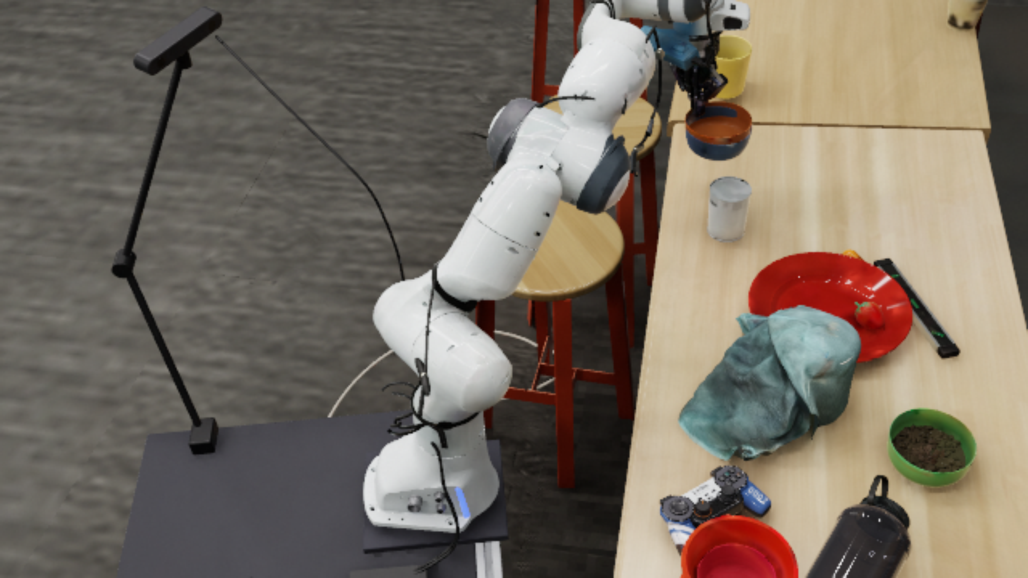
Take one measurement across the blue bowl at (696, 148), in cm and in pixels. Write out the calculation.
Actual size ≈ 10.4 cm
Edge pixels: (689, 145), (748, 144)
Apparent size = √((748 - 689)² + (145 - 144)²) = 59 px
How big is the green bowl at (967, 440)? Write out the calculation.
Actual size ≈ 12.3 cm
Edge pixels: (890, 427), (970, 467)
Apparent size = √((970 - 890)² + (467 - 427)²) = 89 px
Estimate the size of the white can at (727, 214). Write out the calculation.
Actual size ≈ 11.7 cm
Edge pixels: (725, 242), (731, 176)
Apparent size = √((731 - 725)² + (242 - 176)²) = 66 px
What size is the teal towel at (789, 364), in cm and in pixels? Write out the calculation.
Actual size ≈ 25.3 cm
Edge pixels: (735, 455), (821, 311)
Apparent size = √((821 - 735)² + (455 - 311)²) = 168 px
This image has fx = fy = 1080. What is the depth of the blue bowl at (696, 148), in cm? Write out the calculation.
Distance = focal length · actual size / apparent size = 1080 · 10.4 / 59 = 190.4 cm
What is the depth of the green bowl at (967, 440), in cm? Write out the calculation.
Distance = focal length · actual size / apparent size = 1080 · 12.3 / 89 = 149.3 cm
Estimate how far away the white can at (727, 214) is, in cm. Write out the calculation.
Distance = focal length · actual size / apparent size = 1080 · 11.7 / 66 = 191.5 cm
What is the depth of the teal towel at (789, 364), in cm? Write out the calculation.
Distance = focal length · actual size / apparent size = 1080 · 25.3 / 168 = 162.6 cm
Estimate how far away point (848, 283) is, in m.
1.840
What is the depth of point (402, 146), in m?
3.827
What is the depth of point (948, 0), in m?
2.511
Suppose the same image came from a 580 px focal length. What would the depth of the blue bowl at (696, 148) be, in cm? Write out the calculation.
Distance = focal length · actual size / apparent size = 580 · 10.4 / 59 = 102.2 cm
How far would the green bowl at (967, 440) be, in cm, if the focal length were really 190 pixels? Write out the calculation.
Distance = focal length · actual size / apparent size = 190 · 12.3 / 89 = 26.3 cm
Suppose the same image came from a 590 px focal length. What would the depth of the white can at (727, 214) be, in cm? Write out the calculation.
Distance = focal length · actual size / apparent size = 590 · 11.7 / 66 = 104.6 cm
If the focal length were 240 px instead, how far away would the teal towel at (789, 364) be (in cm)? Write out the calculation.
Distance = focal length · actual size / apparent size = 240 · 25.3 / 168 = 36.1 cm
